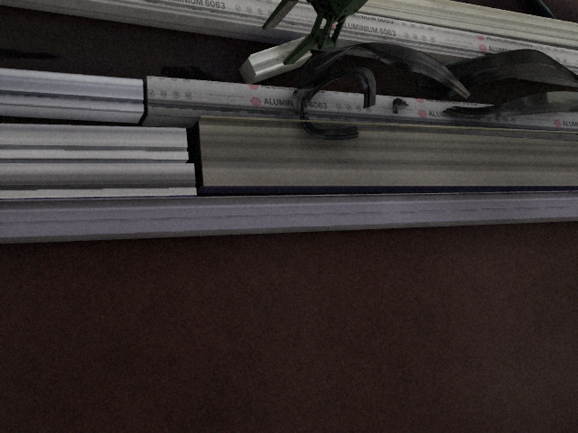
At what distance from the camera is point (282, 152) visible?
1.063 metres

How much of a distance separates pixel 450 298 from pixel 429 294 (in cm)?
4.4

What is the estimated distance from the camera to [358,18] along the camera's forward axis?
1170 mm

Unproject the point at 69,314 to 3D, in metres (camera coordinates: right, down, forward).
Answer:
(-0.309, 0.138, 0.936)

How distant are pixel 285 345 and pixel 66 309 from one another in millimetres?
337

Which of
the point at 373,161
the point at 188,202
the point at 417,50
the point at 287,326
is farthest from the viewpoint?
the point at 417,50

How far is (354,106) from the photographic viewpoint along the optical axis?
1.128m

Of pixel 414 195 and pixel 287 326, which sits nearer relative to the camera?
pixel 287 326

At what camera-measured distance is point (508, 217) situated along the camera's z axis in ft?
3.981

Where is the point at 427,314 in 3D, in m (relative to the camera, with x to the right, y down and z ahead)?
(0.243, 0.172, 1.162)

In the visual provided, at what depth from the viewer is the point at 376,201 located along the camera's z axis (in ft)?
3.648

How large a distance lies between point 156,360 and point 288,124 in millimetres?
423

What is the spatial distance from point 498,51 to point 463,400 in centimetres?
65.9

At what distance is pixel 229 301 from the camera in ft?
3.377

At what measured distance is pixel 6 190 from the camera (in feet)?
2.913

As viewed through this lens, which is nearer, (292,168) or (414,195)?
(292,168)

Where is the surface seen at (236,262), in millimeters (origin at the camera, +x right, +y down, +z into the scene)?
(-83, 73, 1046)

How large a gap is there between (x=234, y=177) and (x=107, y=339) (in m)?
0.303

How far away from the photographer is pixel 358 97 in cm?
113.6

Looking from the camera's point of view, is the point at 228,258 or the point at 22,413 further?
the point at 228,258

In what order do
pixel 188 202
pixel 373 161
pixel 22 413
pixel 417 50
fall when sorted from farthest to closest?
pixel 417 50 → pixel 373 161 → pixel 188 202 → pixel 22 413

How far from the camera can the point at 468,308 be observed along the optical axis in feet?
3.928

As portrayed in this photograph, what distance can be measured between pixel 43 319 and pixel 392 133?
0.638 metres
